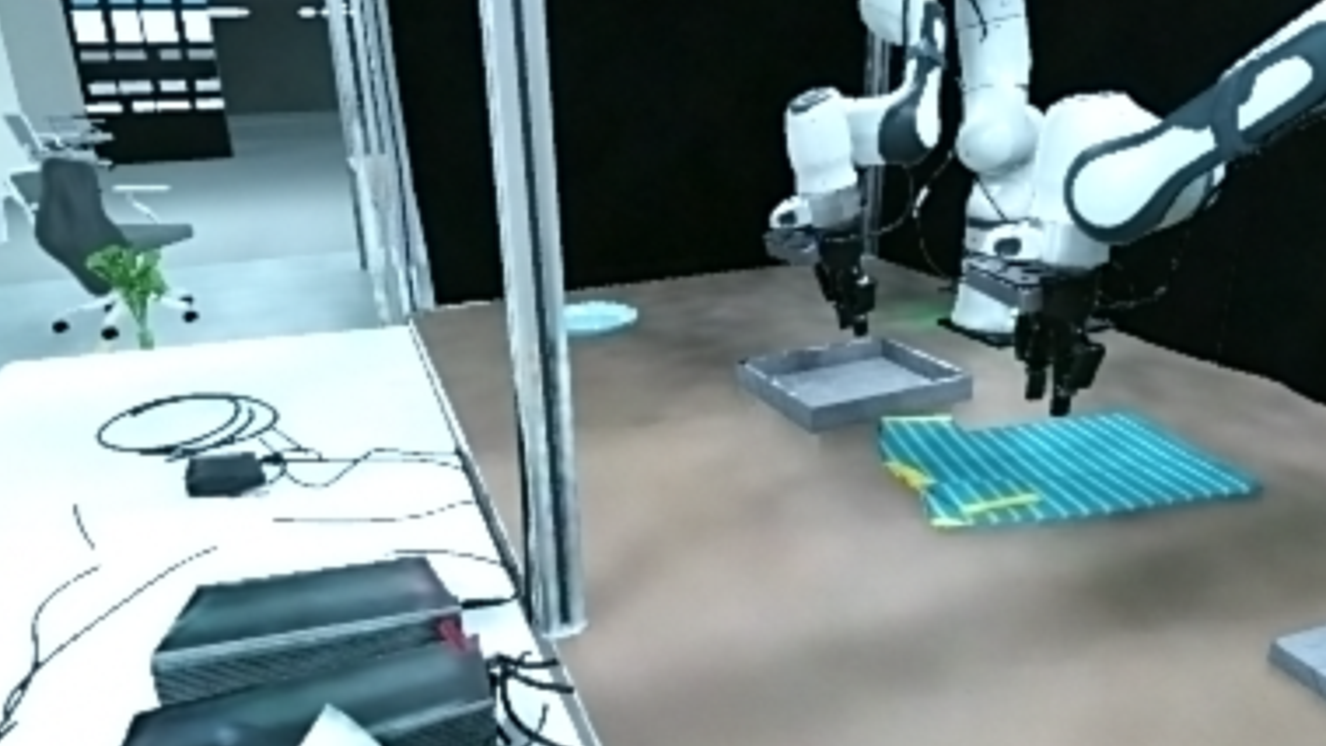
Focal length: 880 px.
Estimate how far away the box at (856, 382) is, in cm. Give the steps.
Actual size: about 30.7 cm
Edges: (762, 399), (951, 367)
Apparent size = sqrt((951 - 762)^2 + (399 - 367)^2) = 192 px
Distance from the camera = focal length * actual size / apparent size = 880 * 30.7 / 192 = 140.7 cm
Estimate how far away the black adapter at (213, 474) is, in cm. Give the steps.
Actual size: about 10.4 cm
Edges: (185, 474), (265, 474)
Apparent size = 265 - 185 = 80 px
Distance from the camera = focal length * actual size / apparent size = 880 * 10.4 / 80 = 114.4 cm
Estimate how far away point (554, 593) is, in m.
0.79
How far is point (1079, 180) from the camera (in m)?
0.84
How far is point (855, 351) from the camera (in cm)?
148.7
